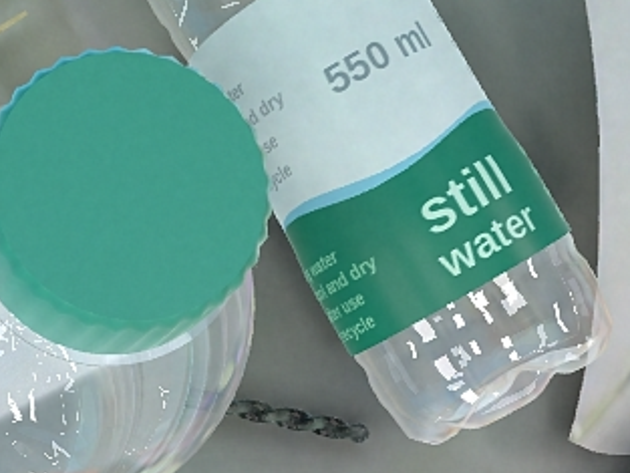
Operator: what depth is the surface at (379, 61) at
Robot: About 13.3in
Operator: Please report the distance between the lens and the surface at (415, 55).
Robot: About 13.5in
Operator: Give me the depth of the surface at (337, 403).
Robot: About 15.0in
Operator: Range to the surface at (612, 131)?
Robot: About 14.9in
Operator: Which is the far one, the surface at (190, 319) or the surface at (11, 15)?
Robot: The surface at (11, 15)
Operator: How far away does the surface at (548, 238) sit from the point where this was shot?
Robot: About 13.5in
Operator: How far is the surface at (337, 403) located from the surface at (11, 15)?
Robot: About 5.3in
